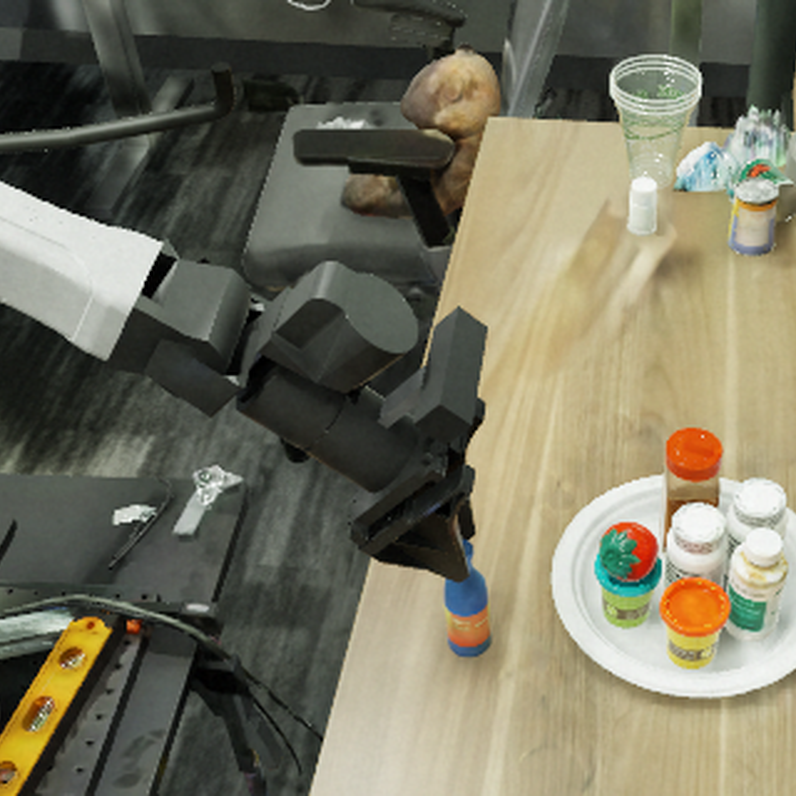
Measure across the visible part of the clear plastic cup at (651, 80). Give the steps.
True size: about 9.6 cm
Endpoints: (609, 80), (701, 80)
Size in the image = 701 - 609 = 92 px
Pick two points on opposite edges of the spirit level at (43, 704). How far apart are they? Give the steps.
True size: about 4.8 cm
Endpoints: (26, 694), (74, 723)
Size in the image = sqrt((74 - 26)^2 + (723 - 694)^2) = 56 px
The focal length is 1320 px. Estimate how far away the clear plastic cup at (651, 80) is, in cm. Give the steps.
Depth = focal length * true size / size in the image = 1320 * 9.6 / 92 = 137.7 cm
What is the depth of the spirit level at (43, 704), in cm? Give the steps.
Depth = focal length * true size / size in the image = 1320 * 4.8 / 56 = 113.1 cm
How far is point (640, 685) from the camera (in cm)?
95.3
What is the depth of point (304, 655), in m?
2.274
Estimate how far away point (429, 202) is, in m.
2.148
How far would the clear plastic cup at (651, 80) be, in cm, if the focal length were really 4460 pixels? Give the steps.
Depth = focal length * true size / size in the image = 4460 * 9.6 / 92 = 465.4 cm
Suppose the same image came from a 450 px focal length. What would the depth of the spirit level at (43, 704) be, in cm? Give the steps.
Depth = focal length * true size / size in the image = 450 * 4.8 / 56 = 38.6 cm
